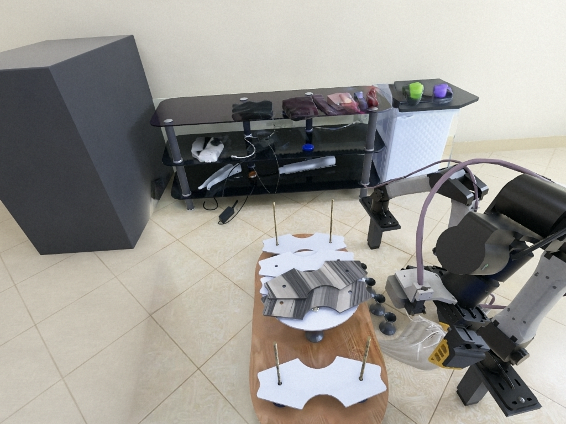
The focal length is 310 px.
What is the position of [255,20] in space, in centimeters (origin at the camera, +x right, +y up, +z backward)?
(-13.3, 93.0, -150.2)

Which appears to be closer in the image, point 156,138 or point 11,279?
point 11,279

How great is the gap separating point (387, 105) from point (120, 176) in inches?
47.52

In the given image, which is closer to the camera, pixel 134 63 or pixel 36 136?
pixel 36 136

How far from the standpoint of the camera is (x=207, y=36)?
153.3 centimetres

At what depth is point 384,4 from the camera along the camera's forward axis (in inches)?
58.38

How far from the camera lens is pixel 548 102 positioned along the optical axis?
1.801m

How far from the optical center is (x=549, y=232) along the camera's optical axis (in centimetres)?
35.1

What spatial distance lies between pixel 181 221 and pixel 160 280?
382 millimetres

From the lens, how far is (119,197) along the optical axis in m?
1.299

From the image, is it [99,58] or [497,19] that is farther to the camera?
[497,19]

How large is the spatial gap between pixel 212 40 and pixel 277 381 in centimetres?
153.7

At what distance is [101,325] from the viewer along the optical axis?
3.573 ft

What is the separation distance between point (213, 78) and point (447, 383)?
1.657m

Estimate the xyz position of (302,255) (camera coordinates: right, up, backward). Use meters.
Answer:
(0.063, -0.139, -0.994)

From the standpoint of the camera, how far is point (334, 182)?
1597mm

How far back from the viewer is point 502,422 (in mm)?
795
